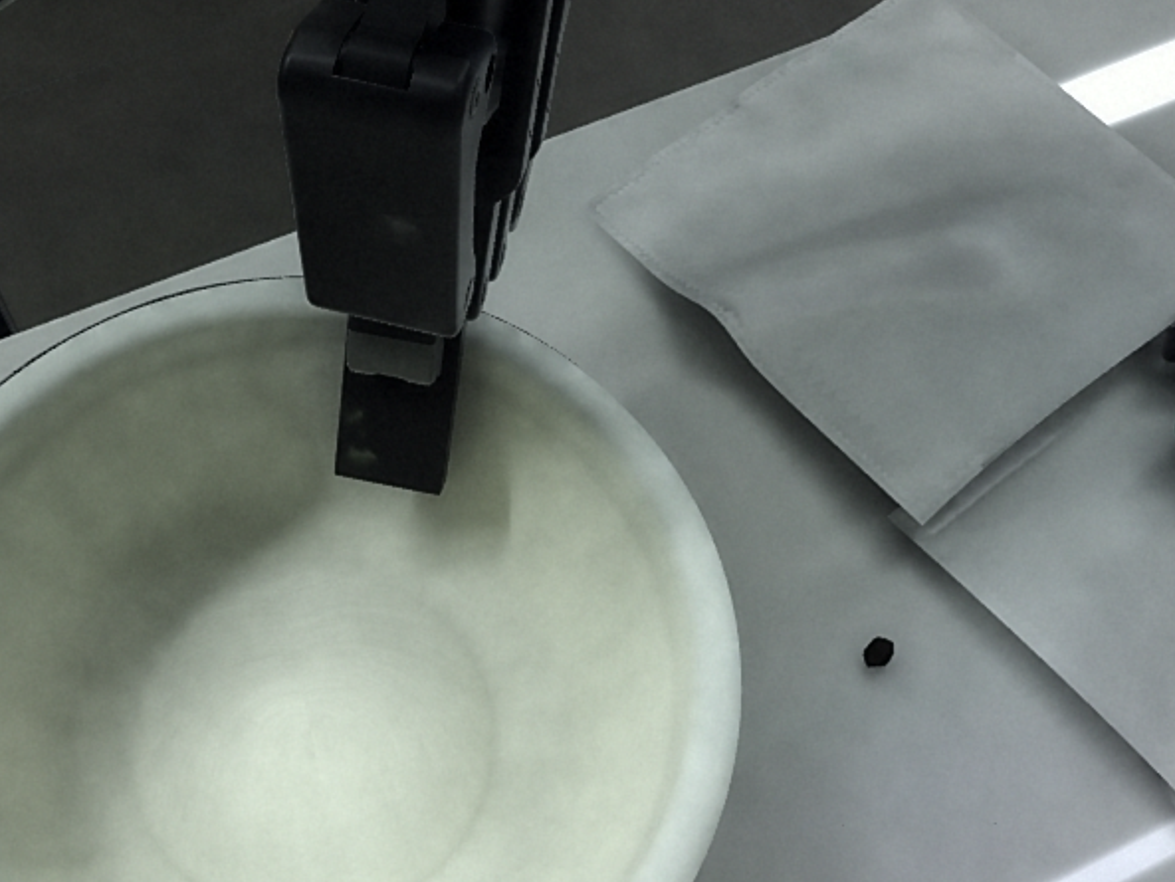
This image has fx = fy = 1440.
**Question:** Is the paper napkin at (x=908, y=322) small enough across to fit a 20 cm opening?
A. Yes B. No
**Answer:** A. Yes

